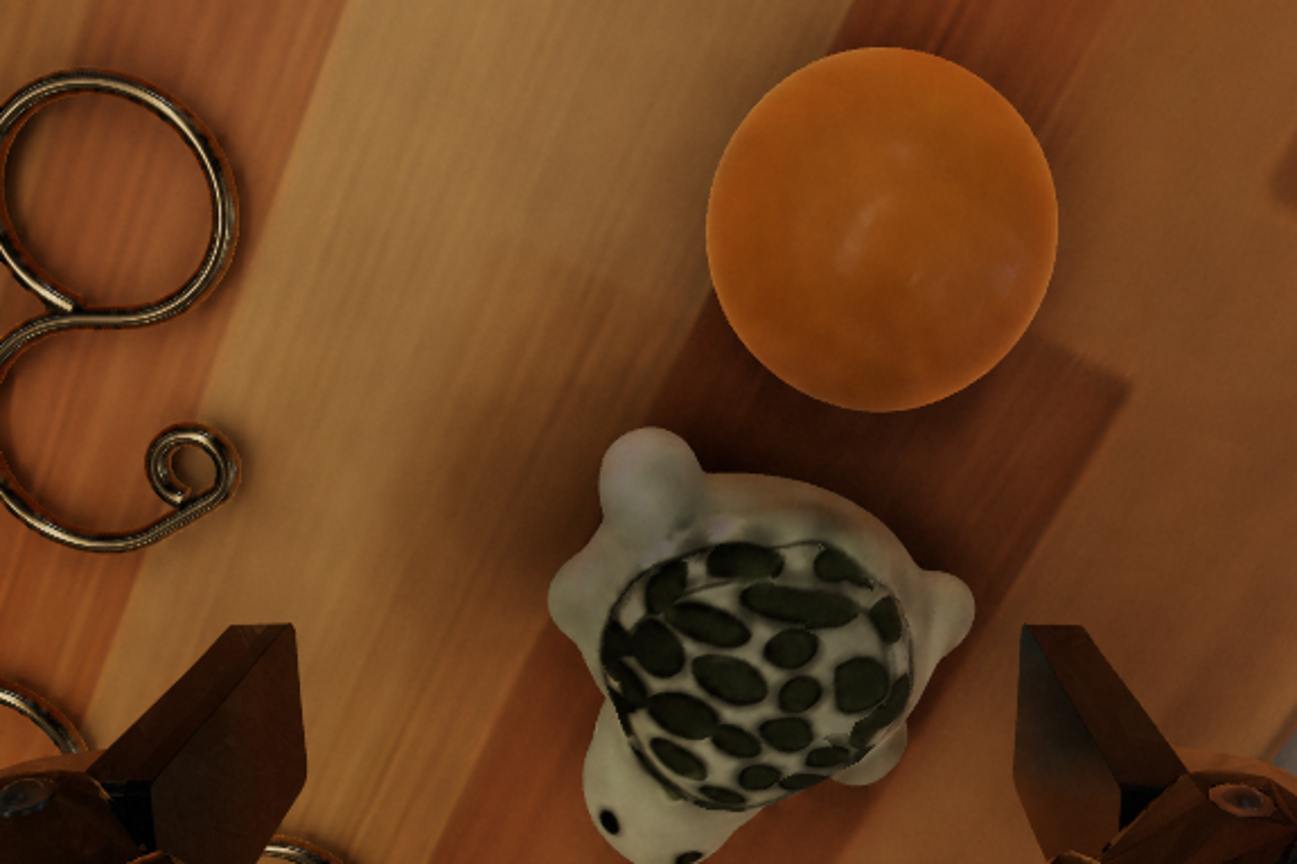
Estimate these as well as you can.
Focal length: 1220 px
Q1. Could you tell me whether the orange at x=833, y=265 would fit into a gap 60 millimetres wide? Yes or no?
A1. yes

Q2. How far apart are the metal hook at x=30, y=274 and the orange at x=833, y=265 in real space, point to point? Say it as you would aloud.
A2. one hundred sixteen millimetres

